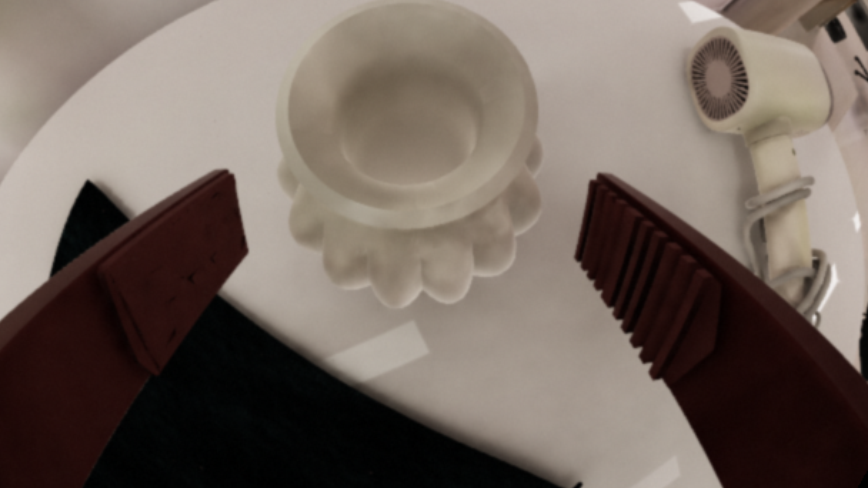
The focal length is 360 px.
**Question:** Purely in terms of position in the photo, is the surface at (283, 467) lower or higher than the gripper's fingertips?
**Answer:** The surface at (283, 467) is lower in the photo.

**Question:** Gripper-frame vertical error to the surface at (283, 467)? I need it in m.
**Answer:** It's 0.145 m down.

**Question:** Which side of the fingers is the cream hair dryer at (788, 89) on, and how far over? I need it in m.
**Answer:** 0.217 m right or so.

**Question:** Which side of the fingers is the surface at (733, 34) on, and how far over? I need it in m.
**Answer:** 0.179 m right or so.

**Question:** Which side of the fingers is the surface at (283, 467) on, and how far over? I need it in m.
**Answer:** 0.068 m left or so.

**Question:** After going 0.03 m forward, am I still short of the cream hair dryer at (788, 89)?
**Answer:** Yes

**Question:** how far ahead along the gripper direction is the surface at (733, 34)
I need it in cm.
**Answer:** Approximately 8.7 cm.

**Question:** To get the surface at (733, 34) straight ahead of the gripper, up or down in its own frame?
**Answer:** Move up.

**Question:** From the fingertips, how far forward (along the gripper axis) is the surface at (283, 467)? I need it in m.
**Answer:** Roughly 0.006 m.

